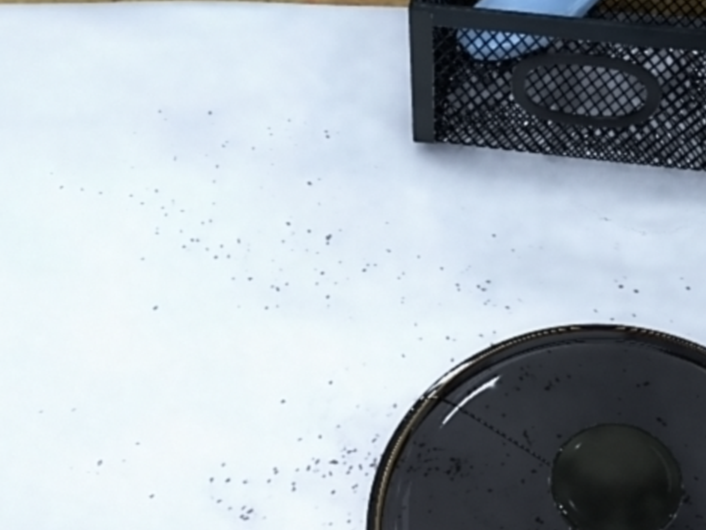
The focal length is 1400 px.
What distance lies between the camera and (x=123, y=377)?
1.307 ft

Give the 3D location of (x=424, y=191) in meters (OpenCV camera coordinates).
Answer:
(0.022, -0.023, 0.429)

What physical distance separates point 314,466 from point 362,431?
1.6cm

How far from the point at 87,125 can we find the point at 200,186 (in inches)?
1.85

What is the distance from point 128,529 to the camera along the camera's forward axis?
0.37 meters

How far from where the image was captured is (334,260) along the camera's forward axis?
1.366 feet

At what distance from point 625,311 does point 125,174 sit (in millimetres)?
161

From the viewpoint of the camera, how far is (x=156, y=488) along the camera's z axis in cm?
37.7

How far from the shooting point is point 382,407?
38.7cm

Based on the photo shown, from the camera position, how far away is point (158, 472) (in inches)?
14.97

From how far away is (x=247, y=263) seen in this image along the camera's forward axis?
16.46 inches

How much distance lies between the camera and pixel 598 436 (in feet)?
1.11

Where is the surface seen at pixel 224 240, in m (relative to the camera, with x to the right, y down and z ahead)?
(-0.039, -0.007, 0.424)

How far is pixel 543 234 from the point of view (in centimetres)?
41.6

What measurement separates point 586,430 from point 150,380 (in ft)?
0.42

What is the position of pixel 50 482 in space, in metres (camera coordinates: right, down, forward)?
(-0.082, 0.059, 0.381)
